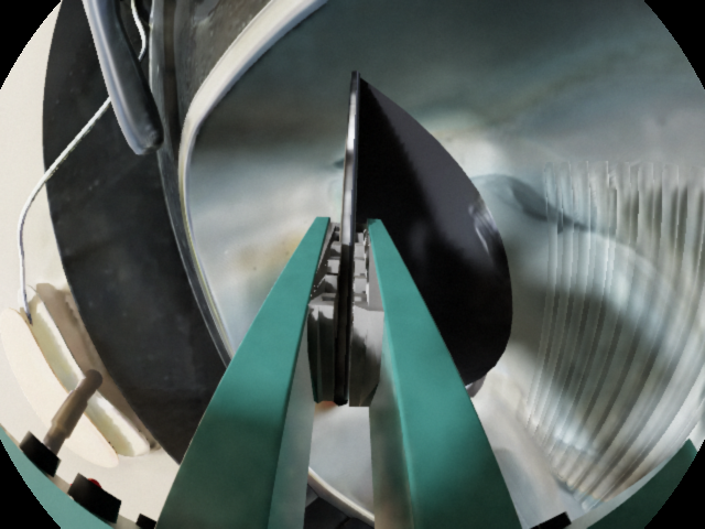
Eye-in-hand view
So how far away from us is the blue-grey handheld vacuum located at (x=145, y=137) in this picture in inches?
6
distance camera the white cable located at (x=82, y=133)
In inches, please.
5
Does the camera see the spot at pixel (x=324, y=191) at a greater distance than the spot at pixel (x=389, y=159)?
Yes
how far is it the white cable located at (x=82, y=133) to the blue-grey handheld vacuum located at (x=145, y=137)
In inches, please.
3
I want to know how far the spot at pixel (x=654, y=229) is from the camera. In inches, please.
3
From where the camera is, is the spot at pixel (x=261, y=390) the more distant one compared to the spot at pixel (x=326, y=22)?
No
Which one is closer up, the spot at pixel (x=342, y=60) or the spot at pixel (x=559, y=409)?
spot at pixel (x=342, y=60)
